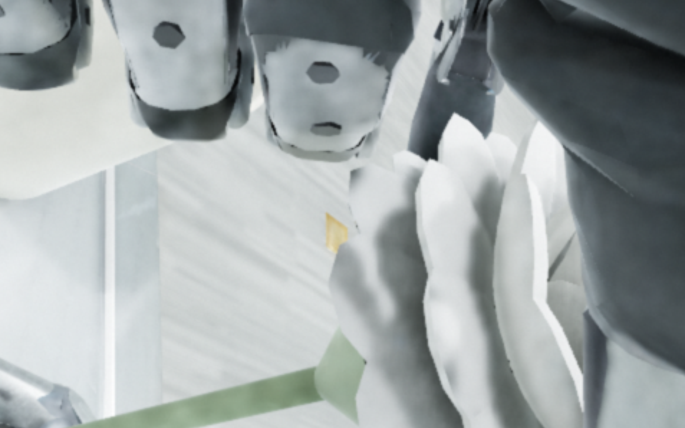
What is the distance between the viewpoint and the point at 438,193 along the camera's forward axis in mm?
86

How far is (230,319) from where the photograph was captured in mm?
1846

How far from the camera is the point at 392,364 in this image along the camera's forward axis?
3.39 inches

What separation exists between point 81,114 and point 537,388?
23.0 centimetres

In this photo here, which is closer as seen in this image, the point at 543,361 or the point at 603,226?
the point at 603,226

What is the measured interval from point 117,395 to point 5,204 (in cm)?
9.2

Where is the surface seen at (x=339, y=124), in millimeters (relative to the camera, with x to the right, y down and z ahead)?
(0, -8, 72)

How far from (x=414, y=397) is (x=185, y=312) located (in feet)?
5.503

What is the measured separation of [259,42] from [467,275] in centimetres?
3.7

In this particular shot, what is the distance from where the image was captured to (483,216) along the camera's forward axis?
96 millimetres

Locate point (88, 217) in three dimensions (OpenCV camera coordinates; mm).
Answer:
(-114, 2, 365)

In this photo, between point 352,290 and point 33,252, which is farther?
point 33,252

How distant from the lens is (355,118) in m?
0.071

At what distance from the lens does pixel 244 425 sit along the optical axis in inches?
70.03

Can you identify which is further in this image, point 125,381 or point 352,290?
point 125,381

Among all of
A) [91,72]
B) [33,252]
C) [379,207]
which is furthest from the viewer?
[33,252]

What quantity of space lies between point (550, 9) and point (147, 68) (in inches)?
1.73

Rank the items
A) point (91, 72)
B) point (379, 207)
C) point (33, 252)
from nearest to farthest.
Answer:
point (379, 207), point (91, 72), point (33, 252)

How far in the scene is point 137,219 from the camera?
389 millimetres

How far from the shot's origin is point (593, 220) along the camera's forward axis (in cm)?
4.1

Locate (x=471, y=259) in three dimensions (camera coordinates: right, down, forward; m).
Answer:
(0.014, 0.005, 0.089)

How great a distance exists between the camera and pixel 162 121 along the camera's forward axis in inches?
3.29

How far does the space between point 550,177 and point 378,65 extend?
0.127ft
